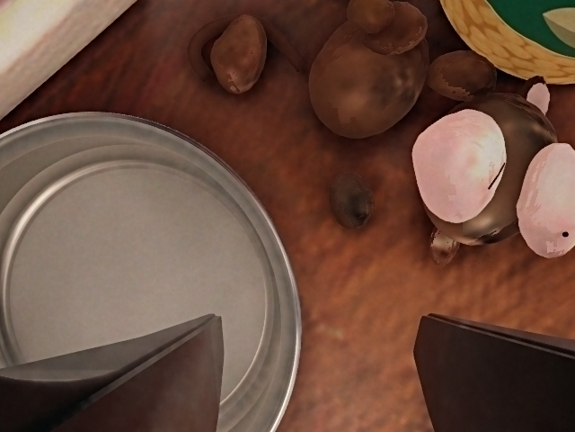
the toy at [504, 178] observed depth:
11.7 cm
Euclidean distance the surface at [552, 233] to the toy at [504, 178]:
1.5 cm
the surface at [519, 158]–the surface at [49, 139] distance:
10.6 cm
